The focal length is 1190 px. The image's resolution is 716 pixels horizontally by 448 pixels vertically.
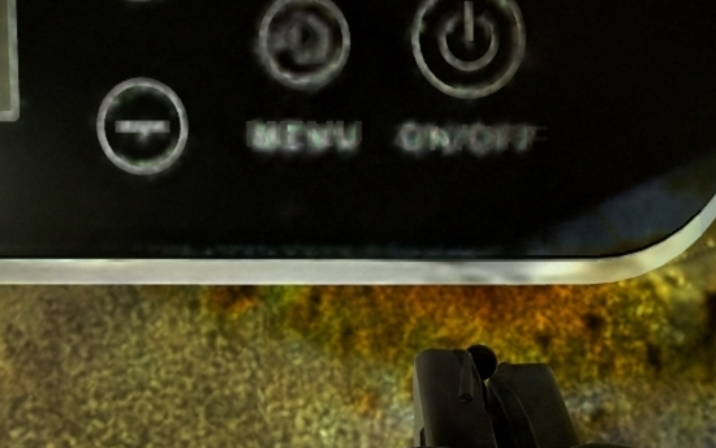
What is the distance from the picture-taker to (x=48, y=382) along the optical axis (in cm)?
21.3

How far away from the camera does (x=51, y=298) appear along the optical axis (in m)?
0.217

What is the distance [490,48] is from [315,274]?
0.042m

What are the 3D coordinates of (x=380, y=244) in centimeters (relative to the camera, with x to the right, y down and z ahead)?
(0.3, 0.3, 17.6)

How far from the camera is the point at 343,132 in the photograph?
17.5 centimetres

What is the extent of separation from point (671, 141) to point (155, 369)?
9.9cm

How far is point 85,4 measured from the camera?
0.175 metres

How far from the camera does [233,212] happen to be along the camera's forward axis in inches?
6.95

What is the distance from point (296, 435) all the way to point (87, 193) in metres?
0.060

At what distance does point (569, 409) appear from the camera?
20.9 cm

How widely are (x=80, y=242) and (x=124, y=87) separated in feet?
0.078

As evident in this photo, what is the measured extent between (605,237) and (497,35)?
3.4cm

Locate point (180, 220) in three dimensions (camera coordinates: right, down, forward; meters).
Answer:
(-0.026, 0.000, 0.177)

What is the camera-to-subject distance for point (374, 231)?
0.176 meters

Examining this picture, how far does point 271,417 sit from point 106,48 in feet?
0.237

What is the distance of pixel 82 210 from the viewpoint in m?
0.177

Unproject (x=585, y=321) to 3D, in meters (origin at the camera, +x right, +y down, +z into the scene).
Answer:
(0.041, 0.018, 0.213)

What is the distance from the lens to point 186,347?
0.701ft
